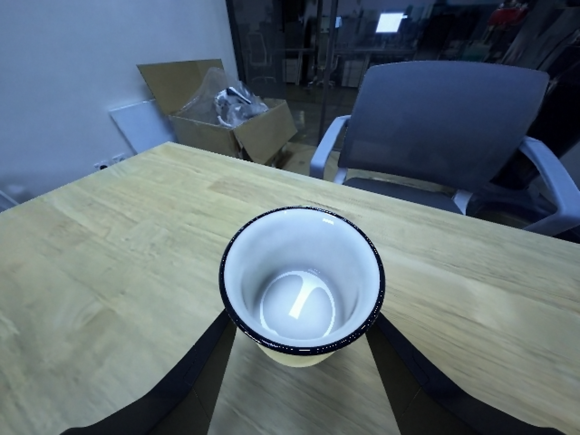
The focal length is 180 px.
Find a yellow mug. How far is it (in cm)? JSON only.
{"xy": [311, 256], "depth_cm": 17.5}
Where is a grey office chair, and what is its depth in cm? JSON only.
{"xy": [430, 102], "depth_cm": 56.7}
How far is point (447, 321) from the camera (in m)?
0.18
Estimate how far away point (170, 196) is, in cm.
32.1
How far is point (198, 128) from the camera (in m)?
1.20
